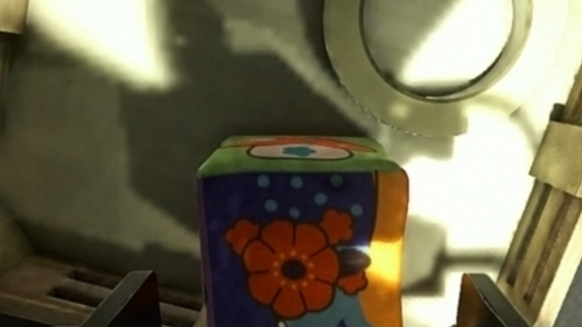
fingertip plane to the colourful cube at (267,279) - 3.5 centimetres
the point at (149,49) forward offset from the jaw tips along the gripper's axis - 11.2 centimetres
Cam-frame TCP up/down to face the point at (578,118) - up
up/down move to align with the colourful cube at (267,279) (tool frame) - down by 1.5 centimetres
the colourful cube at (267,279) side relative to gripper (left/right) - left
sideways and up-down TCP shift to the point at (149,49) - left by 8.3 centimetres, up by 7.6 centimetres
